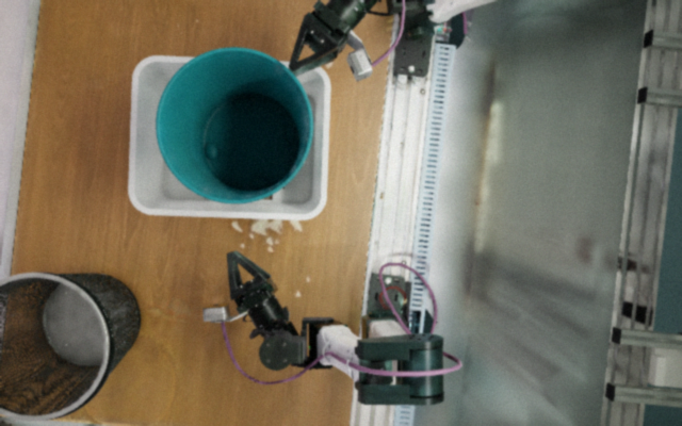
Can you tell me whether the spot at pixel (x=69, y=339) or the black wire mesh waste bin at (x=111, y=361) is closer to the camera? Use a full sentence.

Between the spot at pixel (x=69, y=339) and the black wire mesh waste bin at (x=111, y=361), the one more in the foreground is the black wire mesh waste bin at (x=111, y=361).

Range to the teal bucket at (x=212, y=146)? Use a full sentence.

The teal bucket at (x=212, y=146) lies at roughly 128cm from the camera.

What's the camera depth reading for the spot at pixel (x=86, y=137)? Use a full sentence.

The range from the camera to the spot at pixel (x=86, y=137) is 131cm.

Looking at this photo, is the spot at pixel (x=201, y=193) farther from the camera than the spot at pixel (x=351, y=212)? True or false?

false

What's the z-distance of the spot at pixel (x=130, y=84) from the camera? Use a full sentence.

The camera sees the spot at pixel (x=130, y=84) at a depth of 131cm.

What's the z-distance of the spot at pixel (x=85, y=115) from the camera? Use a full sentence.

The spot at pixel (x=85, y=115) appears at a camera distance of 131cm.

